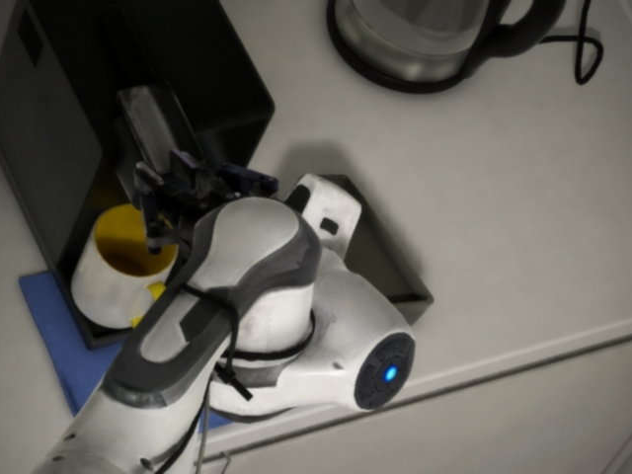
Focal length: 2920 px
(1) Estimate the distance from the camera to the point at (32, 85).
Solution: 2.72 m
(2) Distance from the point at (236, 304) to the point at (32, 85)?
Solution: 0.61 m
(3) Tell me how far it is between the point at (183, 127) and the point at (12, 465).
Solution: 0.35 m
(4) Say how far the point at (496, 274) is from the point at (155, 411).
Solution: 0.90 m
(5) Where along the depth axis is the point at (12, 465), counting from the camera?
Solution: 2.68 m
